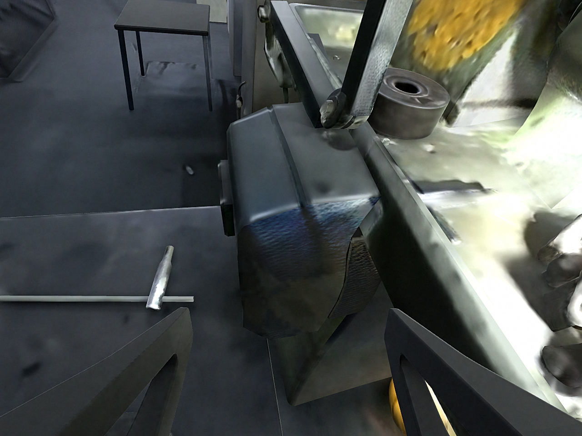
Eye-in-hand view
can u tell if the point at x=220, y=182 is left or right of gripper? left
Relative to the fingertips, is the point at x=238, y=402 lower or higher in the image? lower
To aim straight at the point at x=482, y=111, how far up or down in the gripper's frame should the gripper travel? up 39 millimetres
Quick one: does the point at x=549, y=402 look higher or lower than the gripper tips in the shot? lower
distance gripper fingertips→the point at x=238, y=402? 280 millimetres
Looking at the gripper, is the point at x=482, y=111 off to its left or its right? right
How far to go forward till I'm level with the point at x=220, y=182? 150 millimetres
